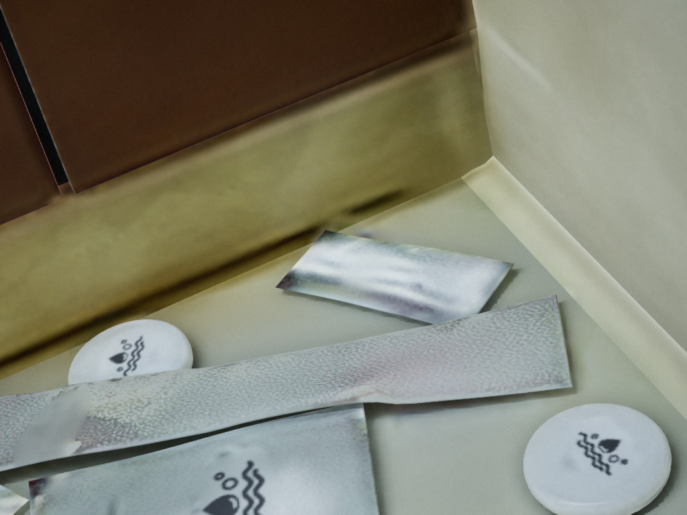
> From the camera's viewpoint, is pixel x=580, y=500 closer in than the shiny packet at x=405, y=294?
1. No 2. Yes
2
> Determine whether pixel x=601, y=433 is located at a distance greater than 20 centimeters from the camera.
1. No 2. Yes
2
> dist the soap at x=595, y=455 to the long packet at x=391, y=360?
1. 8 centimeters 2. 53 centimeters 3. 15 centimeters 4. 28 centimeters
1
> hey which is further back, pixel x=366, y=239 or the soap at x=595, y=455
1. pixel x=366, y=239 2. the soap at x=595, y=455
1
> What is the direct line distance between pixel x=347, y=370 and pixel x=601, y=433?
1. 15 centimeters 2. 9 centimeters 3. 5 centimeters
2
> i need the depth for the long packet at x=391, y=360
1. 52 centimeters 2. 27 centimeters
1
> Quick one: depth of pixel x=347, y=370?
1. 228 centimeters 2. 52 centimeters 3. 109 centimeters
2
